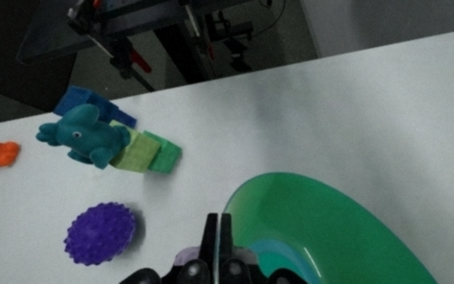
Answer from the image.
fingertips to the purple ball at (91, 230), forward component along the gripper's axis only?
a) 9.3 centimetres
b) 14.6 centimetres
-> a) 9.3 centimetres
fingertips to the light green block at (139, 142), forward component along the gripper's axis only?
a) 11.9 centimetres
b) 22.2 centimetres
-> a) 11.9 centimetres
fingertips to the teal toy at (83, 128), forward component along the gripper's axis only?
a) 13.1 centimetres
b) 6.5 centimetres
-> b) 6.5 centimetres
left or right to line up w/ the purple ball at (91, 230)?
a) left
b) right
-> a) left
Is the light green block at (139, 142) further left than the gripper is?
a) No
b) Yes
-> b) Yes
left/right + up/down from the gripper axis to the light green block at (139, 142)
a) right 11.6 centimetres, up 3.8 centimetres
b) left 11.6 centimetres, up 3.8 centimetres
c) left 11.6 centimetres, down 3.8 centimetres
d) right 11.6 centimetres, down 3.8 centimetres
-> b) left 11.6 centimetres, up 3.8 centimetres
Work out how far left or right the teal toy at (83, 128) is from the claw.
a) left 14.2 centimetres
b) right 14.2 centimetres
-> a) left 14.2 centimetres
